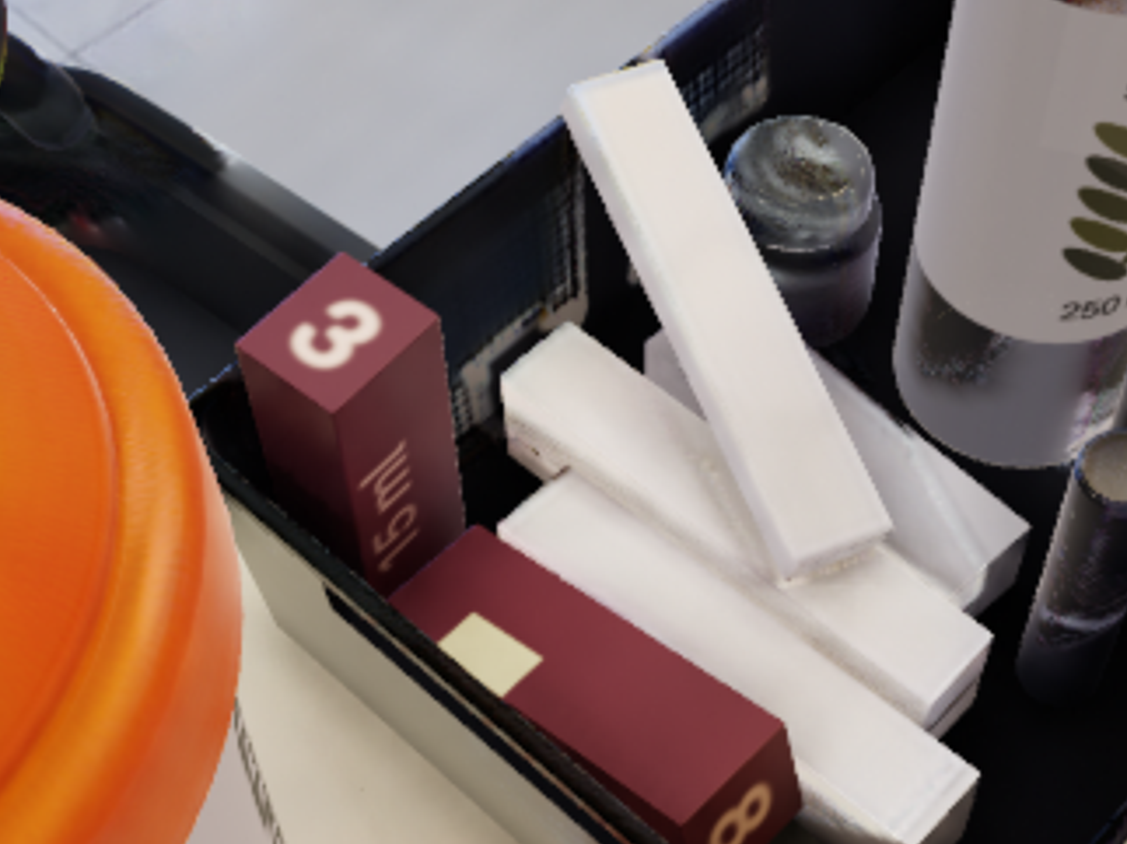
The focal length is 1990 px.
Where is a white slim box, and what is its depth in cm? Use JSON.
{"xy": [659, 155], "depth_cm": 35.9}
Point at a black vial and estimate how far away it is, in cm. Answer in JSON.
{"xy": [1086, 625], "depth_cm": 33.4}
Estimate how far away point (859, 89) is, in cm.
44.2
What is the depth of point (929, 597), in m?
0.343
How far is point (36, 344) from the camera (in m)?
0.164
